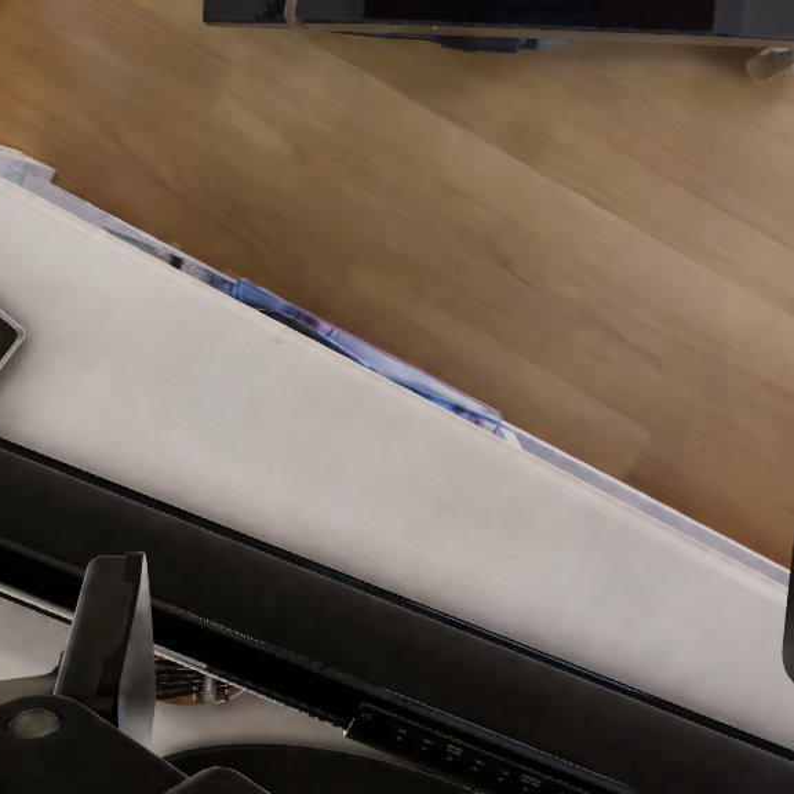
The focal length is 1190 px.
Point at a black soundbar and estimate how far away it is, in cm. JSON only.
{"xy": [401, 691], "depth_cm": 57.2}
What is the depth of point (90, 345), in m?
0.658
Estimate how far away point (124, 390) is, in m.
0.659
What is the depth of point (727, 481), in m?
1.238
